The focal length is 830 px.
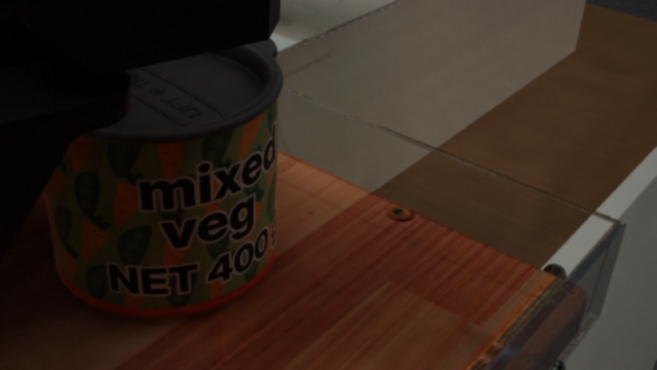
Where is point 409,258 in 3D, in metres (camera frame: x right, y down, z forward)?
(0.024, 0.022, 0.250)

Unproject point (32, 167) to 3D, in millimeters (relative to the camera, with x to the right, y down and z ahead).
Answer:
(-39, -2, 109)

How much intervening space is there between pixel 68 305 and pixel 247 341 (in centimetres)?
5.1

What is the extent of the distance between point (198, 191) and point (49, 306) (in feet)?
0.189

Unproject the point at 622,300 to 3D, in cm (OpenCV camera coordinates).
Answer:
(18.2, 7.1, 51.4)

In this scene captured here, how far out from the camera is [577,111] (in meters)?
0.516

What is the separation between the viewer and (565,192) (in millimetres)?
436

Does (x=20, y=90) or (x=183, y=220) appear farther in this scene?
(x=183, y=220)

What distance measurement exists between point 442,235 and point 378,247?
22 millimetres

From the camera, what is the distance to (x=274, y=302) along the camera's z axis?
9.08 inches

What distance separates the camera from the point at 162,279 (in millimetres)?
215

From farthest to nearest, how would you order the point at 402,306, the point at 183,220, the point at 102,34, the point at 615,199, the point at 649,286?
1. the point at 649,286
2. the point at 615,199
3. the point at 402,306
4. the point at 183,220
5. the point at 102,34

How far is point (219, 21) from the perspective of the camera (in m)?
0.112

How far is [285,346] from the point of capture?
21.6cm

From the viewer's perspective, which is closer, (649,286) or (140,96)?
(140,96)

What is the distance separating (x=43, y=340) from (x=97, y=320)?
0.014m

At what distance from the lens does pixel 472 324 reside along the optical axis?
227 millimetres

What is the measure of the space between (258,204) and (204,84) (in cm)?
3.6

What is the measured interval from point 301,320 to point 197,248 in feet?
0.116

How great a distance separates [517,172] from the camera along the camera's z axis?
45.1cm

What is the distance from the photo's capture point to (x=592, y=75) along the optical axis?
1.846 ft

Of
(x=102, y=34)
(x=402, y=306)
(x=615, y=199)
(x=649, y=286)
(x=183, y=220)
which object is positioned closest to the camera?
(x=102, y=34)

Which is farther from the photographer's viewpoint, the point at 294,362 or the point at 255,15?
the point at 294,362
